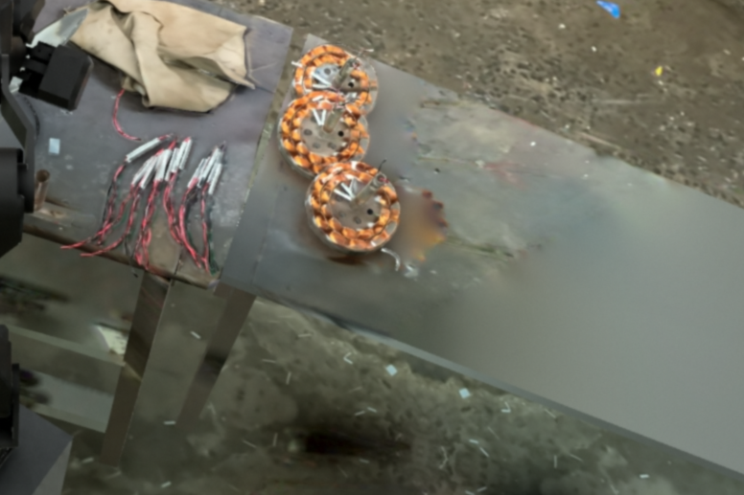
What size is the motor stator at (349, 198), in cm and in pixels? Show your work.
Real size ≈ 12.3 cm
Edges: (340, 161), (364, 254)
Size in pixels = √((364 − 340)² + (254 − 161)²) = 96 px
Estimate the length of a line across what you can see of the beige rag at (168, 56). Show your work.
Real size ≈ 23.4 cm
Edges: (71, 42), (245, 68)
Size in pixels = √((245 − 71)² + (68 − 42)²) = 176 px
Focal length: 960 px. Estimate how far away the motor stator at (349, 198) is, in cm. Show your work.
Depth = focal length × real size ÷ size in pixels = 960 × 12.3 ÷ 96 = 123.0 cm
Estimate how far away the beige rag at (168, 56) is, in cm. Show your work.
Depth = focal length × real size ÷ size in pixels = 960 × 23.4 ÷ 176 = 127.6 cm
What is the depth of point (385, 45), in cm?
278.8
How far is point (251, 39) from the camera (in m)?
1.348
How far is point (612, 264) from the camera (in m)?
1.320
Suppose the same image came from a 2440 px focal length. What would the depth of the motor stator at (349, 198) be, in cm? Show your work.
Depth = focal length × real size ÷ size in pixels = 2440 × 12.3 ÷ 96 = 312.6 cm
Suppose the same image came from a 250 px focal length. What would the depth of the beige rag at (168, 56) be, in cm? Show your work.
Depth = focal length × real size ÷ size in pixels = 250 × 23.4 ÷ 176 = 33.2 cm
